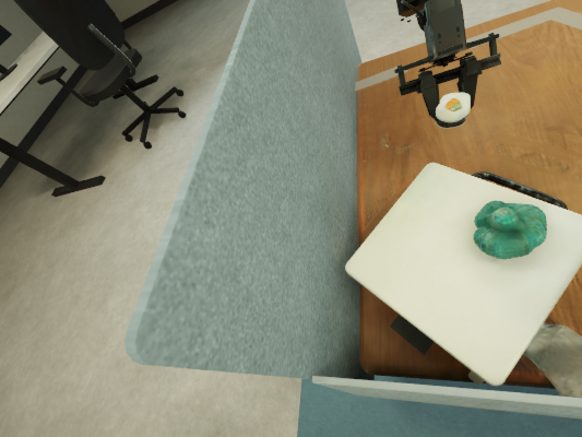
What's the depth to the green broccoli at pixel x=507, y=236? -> approx. 8.4 inches
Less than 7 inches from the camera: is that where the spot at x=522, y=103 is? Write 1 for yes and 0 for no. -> 0
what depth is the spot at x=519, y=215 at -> approx. 8.3 inches
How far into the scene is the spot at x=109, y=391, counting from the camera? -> approx. 54.6 inches
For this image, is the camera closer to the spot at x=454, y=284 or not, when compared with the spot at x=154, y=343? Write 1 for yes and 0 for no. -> 0
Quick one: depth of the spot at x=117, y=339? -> approx. 60.2 inches
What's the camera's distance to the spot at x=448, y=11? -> approx. 10.0 inches
